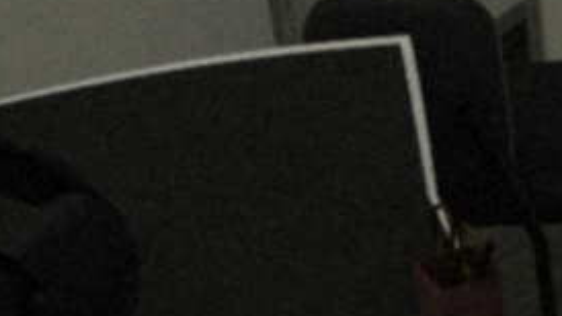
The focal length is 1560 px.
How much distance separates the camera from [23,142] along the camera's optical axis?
1.818m

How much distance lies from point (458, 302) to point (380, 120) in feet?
1.678

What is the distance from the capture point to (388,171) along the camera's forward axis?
1608mm

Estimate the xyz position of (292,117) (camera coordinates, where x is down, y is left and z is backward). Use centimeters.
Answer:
(-4.5, -1.3, -176.6)

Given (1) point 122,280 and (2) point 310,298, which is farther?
(2) point 310,298

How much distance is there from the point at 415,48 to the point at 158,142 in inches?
17.90

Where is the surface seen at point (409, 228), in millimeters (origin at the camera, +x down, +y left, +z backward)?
(68, -123, -1494)

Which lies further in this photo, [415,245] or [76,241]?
[415,245]

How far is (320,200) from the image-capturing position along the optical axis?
1575 mm

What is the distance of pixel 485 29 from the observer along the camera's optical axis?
2.030 m

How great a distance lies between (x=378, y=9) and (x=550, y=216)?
1.248ft

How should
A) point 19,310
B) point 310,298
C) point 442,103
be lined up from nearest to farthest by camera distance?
point 19,310
point 310,298
point 442,103

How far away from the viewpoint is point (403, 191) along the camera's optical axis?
1.563 meters

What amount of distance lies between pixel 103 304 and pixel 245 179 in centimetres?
88.0

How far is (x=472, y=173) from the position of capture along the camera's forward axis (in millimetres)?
2127

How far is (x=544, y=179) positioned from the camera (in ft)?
7.031

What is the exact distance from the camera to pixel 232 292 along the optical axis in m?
1.442
